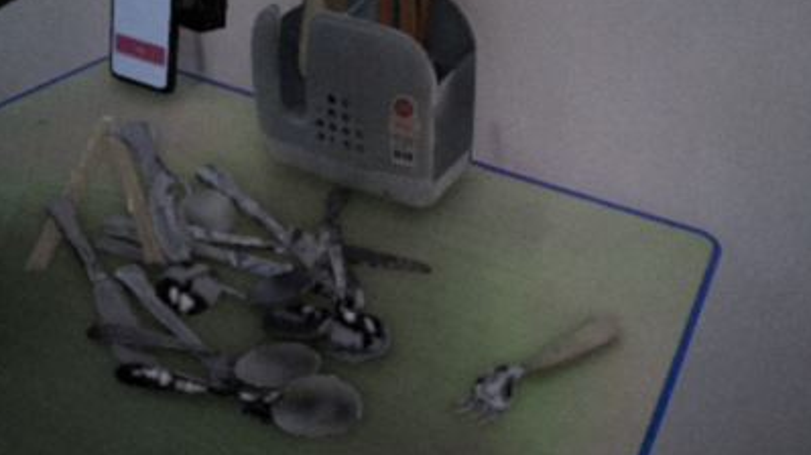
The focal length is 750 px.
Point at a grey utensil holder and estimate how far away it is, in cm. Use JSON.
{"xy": [409, 110], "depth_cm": 56.5}
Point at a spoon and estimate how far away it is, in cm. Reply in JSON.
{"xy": [305, 405], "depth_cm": 45.7}
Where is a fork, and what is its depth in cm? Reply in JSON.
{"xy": [501, 393], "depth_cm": 47.8}
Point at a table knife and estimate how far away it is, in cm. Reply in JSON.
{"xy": [137, 131], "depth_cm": 68.2}
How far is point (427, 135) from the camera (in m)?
0.57
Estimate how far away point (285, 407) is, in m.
0.45
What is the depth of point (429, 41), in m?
0.61
